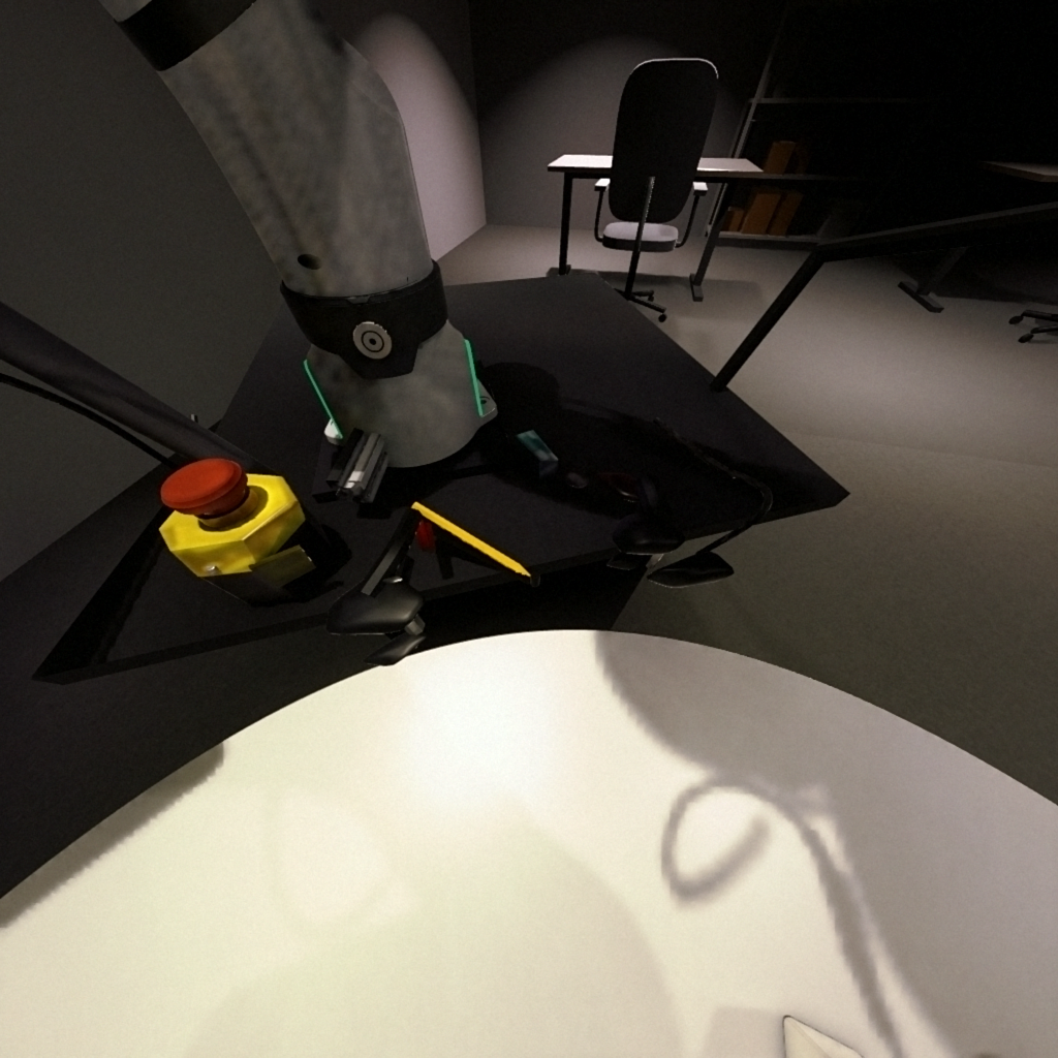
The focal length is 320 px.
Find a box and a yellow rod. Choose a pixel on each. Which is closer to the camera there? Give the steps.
Box: pixel (539, 460), depth ≈ 31.0 cm
Yellow rod: pixel (477, 545), depth ≈ 25.3 cm
Depths: 25.3 < 31.0
Closer to the camera: yellow rod
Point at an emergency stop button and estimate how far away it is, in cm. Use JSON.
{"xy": [215, 531], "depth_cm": 20.4}
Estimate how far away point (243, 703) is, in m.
0.900
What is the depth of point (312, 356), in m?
0.270
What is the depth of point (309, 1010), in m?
0.174
